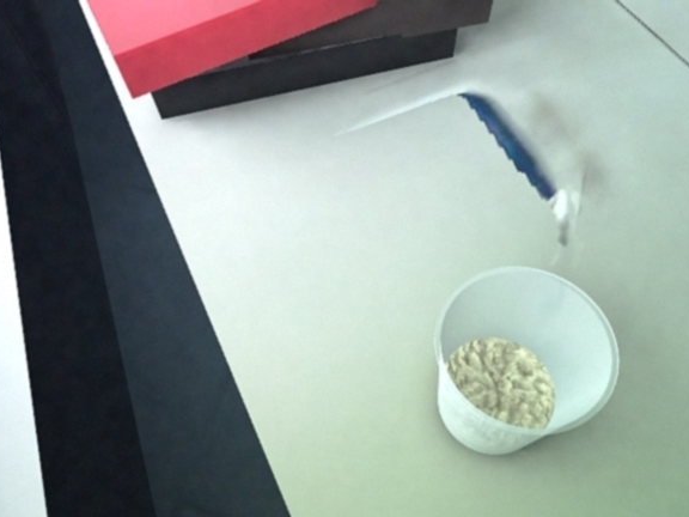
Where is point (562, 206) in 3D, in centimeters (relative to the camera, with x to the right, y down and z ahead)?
(14.6, -3.5, 42.3)

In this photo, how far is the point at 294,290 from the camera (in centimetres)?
39.8

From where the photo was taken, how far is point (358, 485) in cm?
33.9

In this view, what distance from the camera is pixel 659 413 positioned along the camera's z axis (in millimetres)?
354

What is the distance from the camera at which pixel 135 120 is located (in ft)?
1.554

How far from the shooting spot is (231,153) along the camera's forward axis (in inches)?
17.89

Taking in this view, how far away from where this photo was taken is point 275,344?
38.0 centimetres

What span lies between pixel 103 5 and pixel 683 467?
1.427 ft

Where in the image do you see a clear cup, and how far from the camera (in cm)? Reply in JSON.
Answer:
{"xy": [506, 336], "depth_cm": 35.1}

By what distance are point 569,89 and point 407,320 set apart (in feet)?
0.748

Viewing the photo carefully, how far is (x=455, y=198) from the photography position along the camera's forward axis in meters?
0.429

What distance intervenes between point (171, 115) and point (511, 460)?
1.117 ft

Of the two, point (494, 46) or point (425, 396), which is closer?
point (425, 396)

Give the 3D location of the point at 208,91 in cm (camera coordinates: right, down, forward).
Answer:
(-10.2, -12.6, 46.1)

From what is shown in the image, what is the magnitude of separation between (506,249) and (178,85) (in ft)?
0.855

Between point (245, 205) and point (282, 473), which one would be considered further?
point (245, 205)

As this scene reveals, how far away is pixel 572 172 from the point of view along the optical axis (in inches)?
17.17

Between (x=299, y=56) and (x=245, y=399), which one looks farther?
(x=299, y=56)
